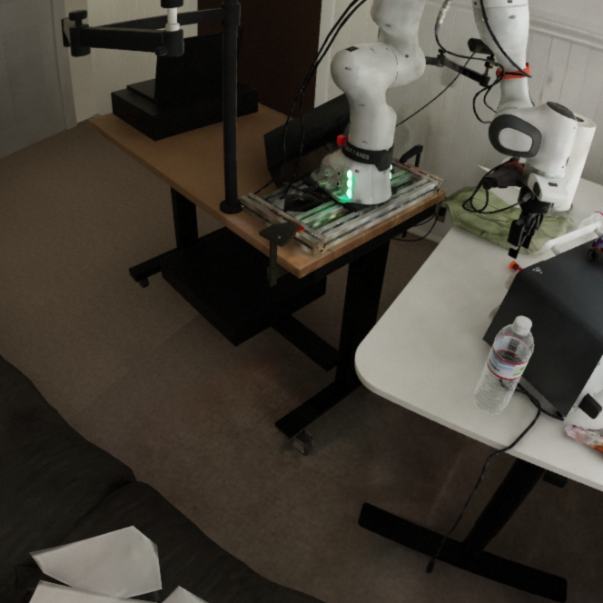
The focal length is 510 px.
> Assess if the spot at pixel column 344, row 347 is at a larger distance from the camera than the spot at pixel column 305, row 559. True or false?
true
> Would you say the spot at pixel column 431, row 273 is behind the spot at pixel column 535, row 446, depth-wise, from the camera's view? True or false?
true
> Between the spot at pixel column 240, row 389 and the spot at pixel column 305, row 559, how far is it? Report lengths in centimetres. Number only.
66
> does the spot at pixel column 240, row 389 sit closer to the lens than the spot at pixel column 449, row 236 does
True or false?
false
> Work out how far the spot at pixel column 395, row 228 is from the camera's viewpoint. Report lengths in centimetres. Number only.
133
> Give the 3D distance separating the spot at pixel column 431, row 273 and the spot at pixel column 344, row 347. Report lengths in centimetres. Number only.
51
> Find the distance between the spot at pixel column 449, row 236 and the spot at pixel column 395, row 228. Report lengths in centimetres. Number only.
16
